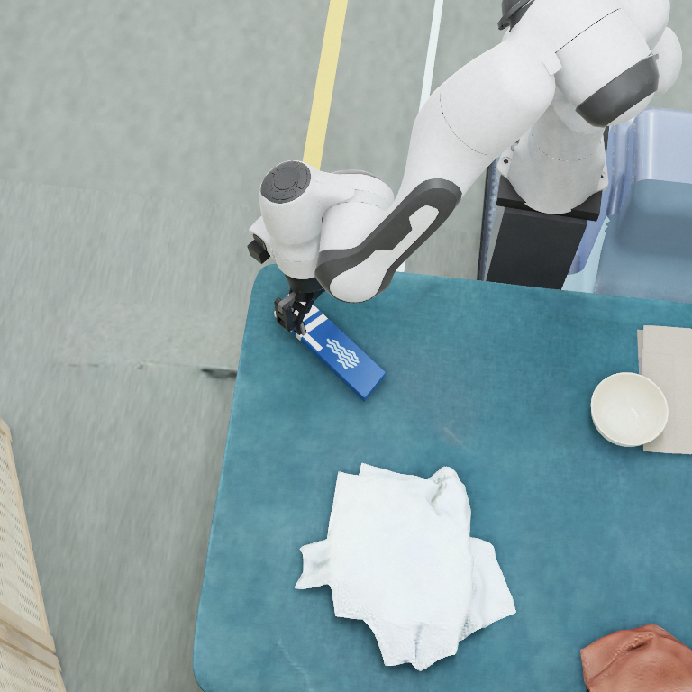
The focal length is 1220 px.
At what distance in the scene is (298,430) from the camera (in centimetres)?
189.6

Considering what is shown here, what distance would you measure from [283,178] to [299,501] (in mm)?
514

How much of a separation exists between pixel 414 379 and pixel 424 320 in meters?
0.104

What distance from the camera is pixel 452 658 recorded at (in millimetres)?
1764

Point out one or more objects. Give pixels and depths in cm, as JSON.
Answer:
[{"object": "white cloth", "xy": [409, 524], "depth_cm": 178.5}, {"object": "cream bowl", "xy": [623, 398], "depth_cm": 191.0}, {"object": "toothpaste box", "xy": [348, 352], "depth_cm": 192.6}]

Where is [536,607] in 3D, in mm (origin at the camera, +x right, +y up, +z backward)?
(280, -384, -1793)

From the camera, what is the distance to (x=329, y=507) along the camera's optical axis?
1849 millimetres

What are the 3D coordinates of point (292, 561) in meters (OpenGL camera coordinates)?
(-0.080, -0.321, -1.816)

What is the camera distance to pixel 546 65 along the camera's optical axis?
139.4cm

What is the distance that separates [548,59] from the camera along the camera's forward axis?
139.6cm

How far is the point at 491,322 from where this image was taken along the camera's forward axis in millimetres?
1970

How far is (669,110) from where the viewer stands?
2.099m

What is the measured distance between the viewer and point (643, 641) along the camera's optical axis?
1738 millimetres

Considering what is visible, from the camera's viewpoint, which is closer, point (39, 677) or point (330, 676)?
point (330, 676)

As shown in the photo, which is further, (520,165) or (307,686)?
(520,165)

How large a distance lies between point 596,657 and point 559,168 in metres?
0.746

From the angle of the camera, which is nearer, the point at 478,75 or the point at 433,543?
the point at 478,75

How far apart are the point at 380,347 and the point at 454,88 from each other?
61.1 cm
